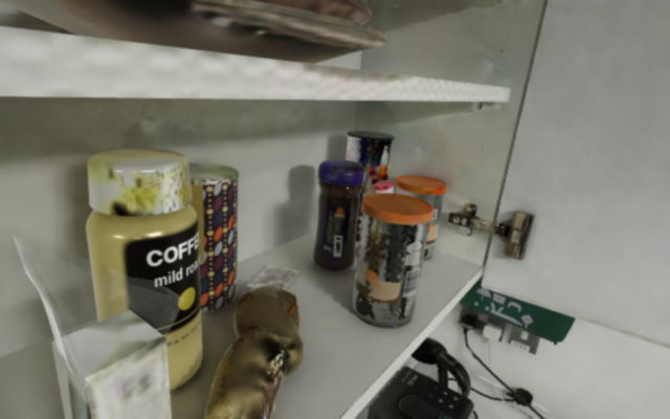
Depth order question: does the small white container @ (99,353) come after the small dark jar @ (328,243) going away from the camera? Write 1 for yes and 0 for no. 0
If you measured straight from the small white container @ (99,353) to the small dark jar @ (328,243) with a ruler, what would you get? 0.361 metres
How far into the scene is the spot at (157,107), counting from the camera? 0.390 metres
